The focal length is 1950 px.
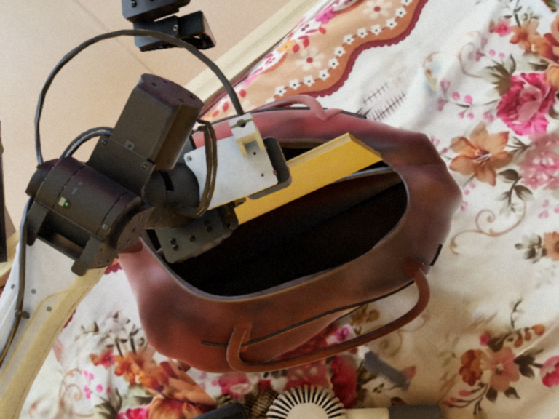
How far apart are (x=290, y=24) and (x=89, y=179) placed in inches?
26.93

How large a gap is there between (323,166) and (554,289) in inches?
16.04

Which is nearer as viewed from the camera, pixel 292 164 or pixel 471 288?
pixel 292 164

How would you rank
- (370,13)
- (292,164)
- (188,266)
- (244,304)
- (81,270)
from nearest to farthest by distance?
(81,270)
(292,164)
(244,304)
(188,266)
(370,13)

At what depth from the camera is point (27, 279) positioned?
4.966 feet

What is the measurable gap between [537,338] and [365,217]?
0.719 ft

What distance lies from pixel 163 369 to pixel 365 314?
0.218 m

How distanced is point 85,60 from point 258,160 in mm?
983

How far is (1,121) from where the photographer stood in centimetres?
254.6

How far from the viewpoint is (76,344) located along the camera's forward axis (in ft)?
6.618

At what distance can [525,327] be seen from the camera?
203.6cm

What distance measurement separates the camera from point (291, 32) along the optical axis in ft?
7.052

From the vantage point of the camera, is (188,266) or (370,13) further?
(370,13)

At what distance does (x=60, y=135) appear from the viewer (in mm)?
2538

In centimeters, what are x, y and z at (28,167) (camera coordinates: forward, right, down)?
(252.4, -32.5, -5.4)

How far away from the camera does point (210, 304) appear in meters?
1.849

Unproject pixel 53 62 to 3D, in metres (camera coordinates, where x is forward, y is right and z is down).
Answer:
(2.573, -0.298, -0.195)

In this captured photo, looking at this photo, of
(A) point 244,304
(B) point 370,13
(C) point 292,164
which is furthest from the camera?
(B) point 370,13

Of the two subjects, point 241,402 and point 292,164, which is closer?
point 292,164

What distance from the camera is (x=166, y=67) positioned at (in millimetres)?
2569

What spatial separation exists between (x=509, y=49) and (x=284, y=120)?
338mm

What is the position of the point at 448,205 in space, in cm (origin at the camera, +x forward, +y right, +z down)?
(190.3, 16.5, -0.4)

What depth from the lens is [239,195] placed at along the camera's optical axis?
162.8 centimetres
